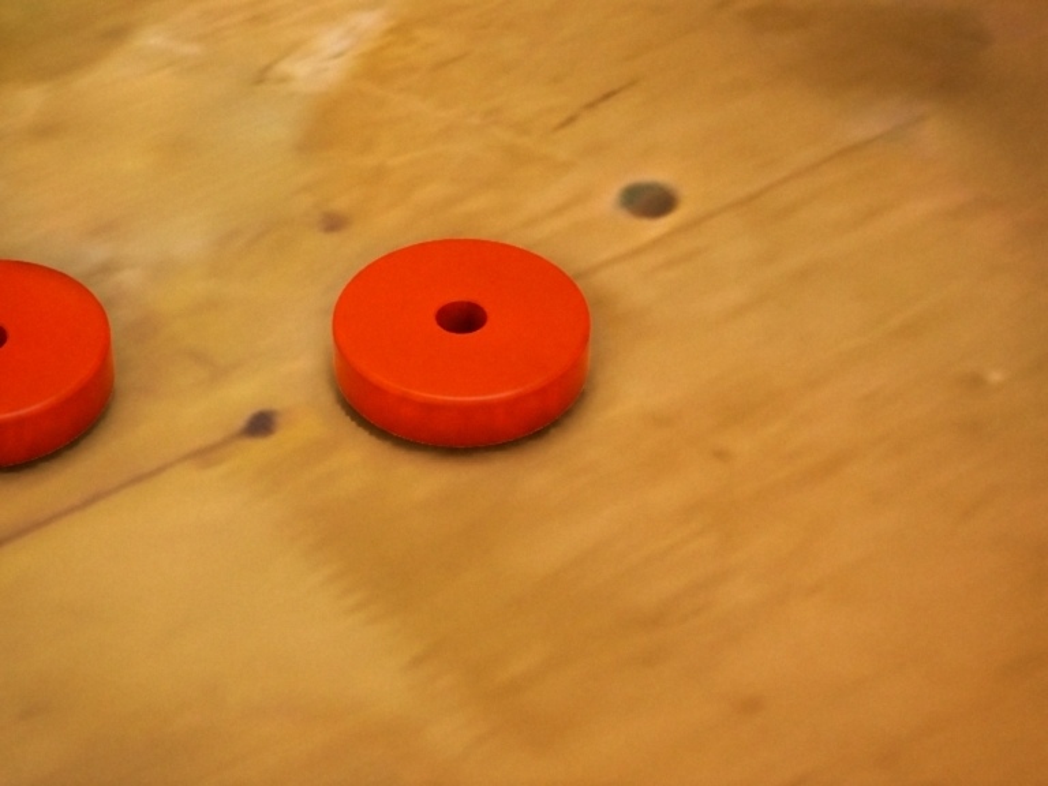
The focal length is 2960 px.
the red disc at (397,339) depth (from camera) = 42.0 centimetres
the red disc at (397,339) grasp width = 3.7 centimetres
